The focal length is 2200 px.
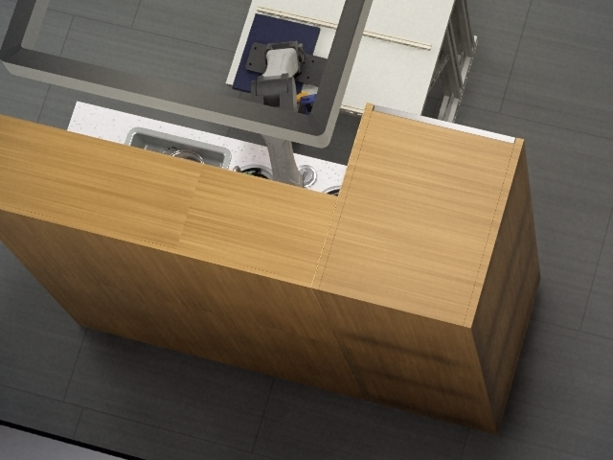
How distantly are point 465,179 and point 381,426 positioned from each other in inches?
43.82

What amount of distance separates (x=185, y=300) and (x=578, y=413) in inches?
41.86

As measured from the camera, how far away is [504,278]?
4.694 metres

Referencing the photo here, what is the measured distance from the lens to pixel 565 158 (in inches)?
217.32

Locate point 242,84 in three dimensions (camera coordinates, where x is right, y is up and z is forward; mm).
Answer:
(-147, 335, 5071)

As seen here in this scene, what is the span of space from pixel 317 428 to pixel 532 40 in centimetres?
113.8

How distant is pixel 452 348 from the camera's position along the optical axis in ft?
14.999

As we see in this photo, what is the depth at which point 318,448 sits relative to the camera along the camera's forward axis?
5.388 m

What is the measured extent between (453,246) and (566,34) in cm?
137.4

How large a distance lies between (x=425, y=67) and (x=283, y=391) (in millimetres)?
931

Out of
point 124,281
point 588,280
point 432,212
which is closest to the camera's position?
point 432,212

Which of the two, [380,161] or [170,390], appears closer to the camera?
[380,161]

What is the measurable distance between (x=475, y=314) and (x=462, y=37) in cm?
131.1

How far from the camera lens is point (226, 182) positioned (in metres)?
4.511

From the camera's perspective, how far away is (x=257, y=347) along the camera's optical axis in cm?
516.6

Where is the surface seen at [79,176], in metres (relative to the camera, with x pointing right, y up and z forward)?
(-0.469, 0.110, 4.558)

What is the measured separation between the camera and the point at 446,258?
4.401 metres

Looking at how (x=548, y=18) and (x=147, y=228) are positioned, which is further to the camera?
(x=548, y=18)

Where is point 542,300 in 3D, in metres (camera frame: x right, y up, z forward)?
(0.582, -0.174, 5.421)

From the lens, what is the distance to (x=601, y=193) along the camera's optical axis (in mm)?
5481

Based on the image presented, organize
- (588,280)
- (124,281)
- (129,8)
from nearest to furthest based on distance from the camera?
(124,281) < (588,280) < (129,8)

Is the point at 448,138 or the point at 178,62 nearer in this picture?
the point at 448,138

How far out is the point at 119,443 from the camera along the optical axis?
5459 millimetres
